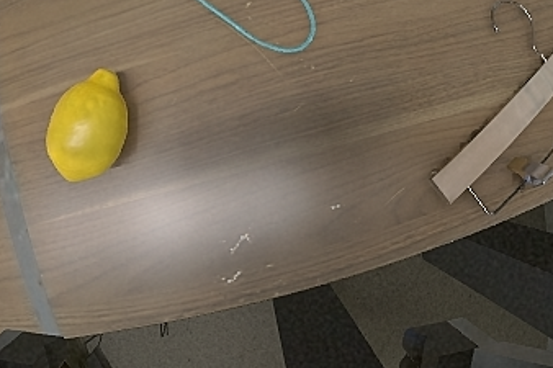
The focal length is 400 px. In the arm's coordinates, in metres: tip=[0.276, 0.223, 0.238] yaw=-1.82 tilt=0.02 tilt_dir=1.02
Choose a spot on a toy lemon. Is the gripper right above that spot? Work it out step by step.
Toy lemon: pixel (89, 143)
Where the gripper would land: (239, 211)
Offset right in the image ≈ -0.102 m
Offset up in the image ≈ 0.058 m
Image right, in the arm's axes = (cos(yaw), sin(yaw)) = (cos(-1.82), sin(-1.82)) = (-0.247, -0.969)
Image up, in the arm's axes = (-sin(yaw), cos(yaw)) = (0.969, -0.247)
Move = offset right × image right + offset up × image up = -0.102 × (-0.247, -0.969) + 0.058 × (0.969, -0.247) = (0.081, 0.085) m
Target = tip + move = (0.276, 0.223) + (0.081, 0.085) = (0.357, 0.308) m
Distance to move = √(0.081² + 0.085²) = 0.117 m
Lined up (within 0.02 m)? 0.117 ≥ 0.02, so no
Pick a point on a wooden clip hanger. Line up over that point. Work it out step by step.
Wooden clip hanger: pixel (499, 139)
Where the gripper would land: (239, 211)
Offset right in the image ≈ 0.228 m
Offset up in the image ≈ 0.054 m
Image right, in the arm's axes = (cos(yaw), sin(yaw)) = (cos(-1.82), sin(-1.82)) = (-0.247, -0.969)
Image up, in the arm's axes = (-sin(yaw), cos(yaw)) = (0.969, -0.247)
Move = offset right × image right + offset up × image up = 0.228 × (-0.247, -0.969) + 0.054 × (0.969, -0.247) = (-0.004, -0.234) m
Target = tip + move = (0.276, 0.223) + (-0.004, -0.234) = (0.272, -0.011) m
Distance to move = √((-0.004)² + (-0.234)²) = 0.234 m
Lined up already (within 0.02 m)? 0.234 ≥ 0.02, so no
